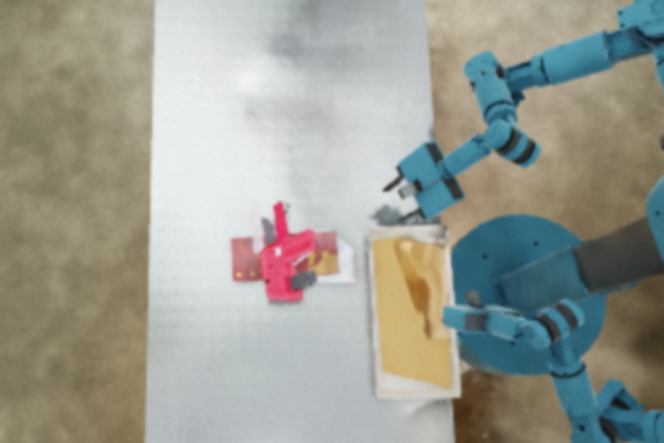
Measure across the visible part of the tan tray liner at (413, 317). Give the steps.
Real size ≈ 34.2 cm
Edge pixels: (407, 236), (418, 380)
Size in pixels = √((418 - 407)² + (380 - 236)²) = 144 px
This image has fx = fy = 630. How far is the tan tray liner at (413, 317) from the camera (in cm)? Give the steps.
Distance = focal length × real size / size in pixels = 630 × 34.2 / 144 = 149.6 cm
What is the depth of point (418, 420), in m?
1.49
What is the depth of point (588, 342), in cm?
213.9
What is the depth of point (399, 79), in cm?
166.8
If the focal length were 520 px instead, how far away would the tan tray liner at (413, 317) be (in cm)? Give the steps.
Distance = focal length × real size / size in pixels = 520 × 34.2 / 144 = 123.5 cm
